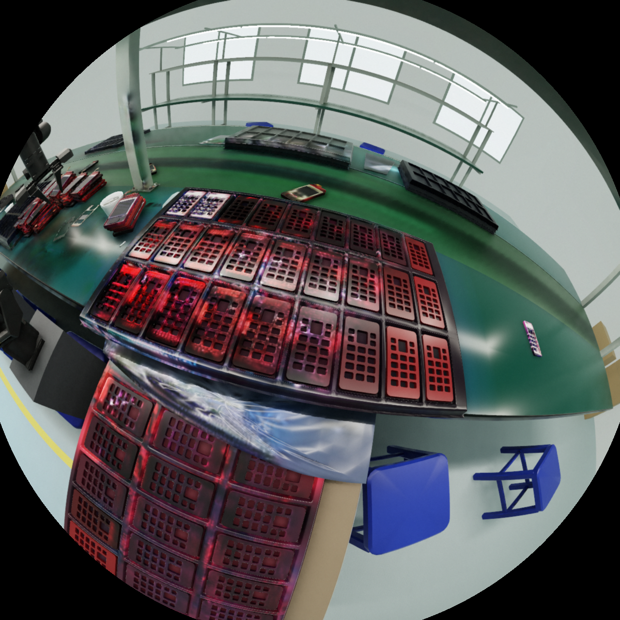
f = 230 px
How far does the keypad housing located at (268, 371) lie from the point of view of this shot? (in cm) Approx. 25.0 centimetres.
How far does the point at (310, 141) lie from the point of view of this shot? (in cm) Approx. 67.7 centimetres.
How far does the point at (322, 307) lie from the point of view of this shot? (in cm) Approx. 31.1 centimetres.
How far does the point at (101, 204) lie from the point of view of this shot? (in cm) Approx. 33.0 centimetres.
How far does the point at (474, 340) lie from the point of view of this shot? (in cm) Approx. 35.2 centimetres.
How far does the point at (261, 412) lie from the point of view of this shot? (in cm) Approx. 27.7 centimetres.
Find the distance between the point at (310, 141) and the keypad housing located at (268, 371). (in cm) Approx. 81.5 centimetres.
